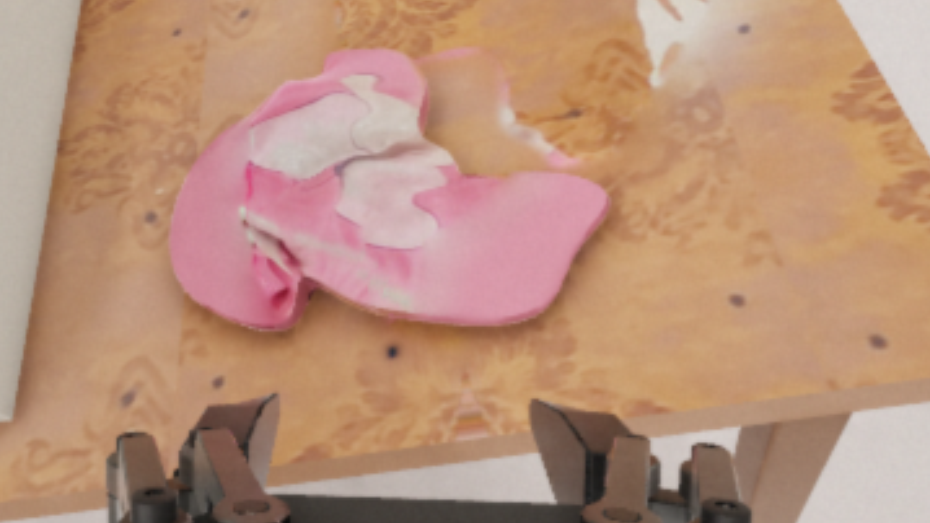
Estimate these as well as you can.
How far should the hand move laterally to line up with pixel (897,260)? Right by 9.3 inches.
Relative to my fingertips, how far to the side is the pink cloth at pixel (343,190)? Left by 1.0 inches.
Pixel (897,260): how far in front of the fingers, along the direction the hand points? 6.9 inches.
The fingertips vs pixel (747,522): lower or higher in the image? Higher.
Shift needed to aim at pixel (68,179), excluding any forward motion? Left by 8.5 inches / up by 1.9 inches.
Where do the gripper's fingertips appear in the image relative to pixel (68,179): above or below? Below.
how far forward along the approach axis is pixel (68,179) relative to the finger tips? 14.1 inches.
